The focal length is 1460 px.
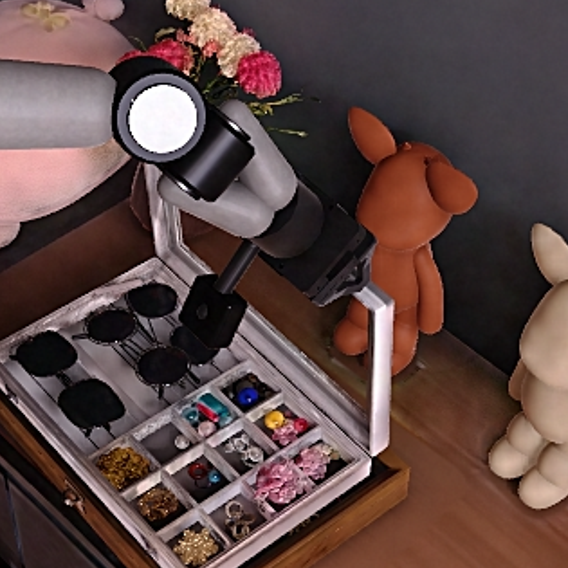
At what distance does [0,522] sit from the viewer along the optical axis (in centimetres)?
151.0

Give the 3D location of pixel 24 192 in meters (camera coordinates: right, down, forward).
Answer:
(-0.271, -0.096, 1.544)

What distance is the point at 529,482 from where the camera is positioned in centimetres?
132.9

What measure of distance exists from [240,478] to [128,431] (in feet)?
0.37

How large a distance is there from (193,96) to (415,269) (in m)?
0.46

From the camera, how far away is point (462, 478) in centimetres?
136.9

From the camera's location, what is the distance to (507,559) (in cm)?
130.8

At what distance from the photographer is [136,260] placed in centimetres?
155.9

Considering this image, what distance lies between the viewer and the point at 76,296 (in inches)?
59.92

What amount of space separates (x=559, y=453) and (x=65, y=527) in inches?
18.18

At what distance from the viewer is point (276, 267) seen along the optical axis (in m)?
1.08

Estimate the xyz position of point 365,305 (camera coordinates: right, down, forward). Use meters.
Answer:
(0.065, 0.017, 1.158)

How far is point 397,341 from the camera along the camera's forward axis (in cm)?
142.2

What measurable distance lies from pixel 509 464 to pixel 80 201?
595 millimetres
